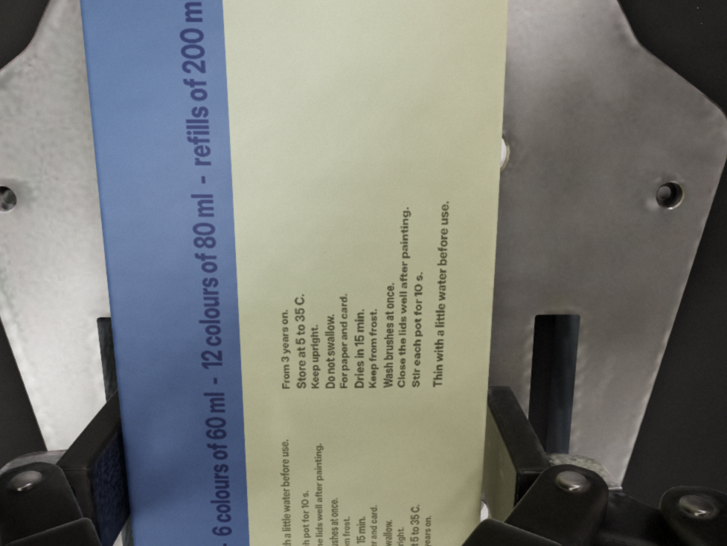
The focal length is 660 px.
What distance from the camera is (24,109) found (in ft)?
0.509

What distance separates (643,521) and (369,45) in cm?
9.1

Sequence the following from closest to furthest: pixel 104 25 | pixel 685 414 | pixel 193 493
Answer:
pixel 104 25, pixel 193 493, pixel 685 414

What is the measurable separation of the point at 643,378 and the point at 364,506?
86mm

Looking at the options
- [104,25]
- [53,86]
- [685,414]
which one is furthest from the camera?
[685,414]

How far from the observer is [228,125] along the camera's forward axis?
11.4 centimetres

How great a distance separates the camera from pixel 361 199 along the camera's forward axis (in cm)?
11.8

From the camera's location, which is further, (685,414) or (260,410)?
(685,414)

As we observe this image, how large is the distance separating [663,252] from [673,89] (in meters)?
0.039

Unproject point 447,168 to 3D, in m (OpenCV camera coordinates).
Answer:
(0.015, -0.018, 0.116)

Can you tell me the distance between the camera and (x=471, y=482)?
133 millimetres

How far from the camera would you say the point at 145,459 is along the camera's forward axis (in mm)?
131

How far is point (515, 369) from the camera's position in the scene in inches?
6.82

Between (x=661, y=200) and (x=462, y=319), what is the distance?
0.074 meters

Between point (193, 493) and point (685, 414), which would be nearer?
point (193, 493)

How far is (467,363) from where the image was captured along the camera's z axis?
126 millimetres

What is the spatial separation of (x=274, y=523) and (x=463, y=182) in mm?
78

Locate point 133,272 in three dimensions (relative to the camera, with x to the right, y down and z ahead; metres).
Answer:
(-0.042, 0.000, 0.121)

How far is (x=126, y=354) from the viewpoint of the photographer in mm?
125

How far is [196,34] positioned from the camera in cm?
11.1

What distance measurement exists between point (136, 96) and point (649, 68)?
0.374ft

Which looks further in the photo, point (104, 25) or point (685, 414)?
point (685, 414)

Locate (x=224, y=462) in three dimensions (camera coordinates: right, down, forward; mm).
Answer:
(-28, 38, 131)
